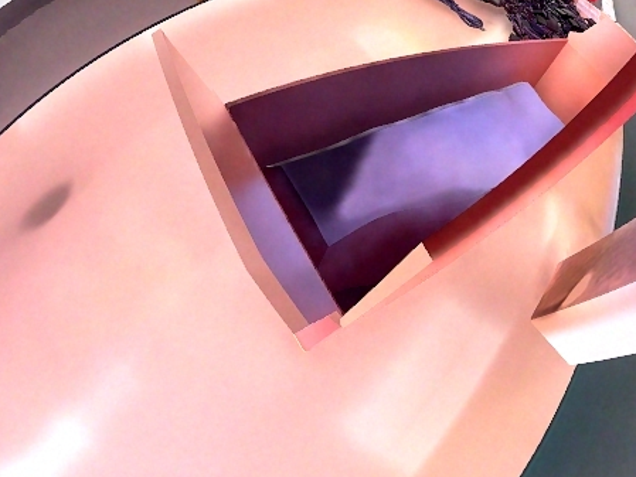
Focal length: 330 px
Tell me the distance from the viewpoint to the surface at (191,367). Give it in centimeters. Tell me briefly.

The surface at (191,367) sits about 11.2 cm away.

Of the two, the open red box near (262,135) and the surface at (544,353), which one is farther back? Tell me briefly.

The farther one is the surface at (544,353).

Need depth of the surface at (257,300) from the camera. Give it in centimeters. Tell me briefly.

Maybe 12.5 cm.

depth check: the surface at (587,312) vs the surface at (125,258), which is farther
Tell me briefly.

Probably the surface at (125,258).

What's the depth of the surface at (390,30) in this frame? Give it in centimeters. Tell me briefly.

That's 20.7 cm.

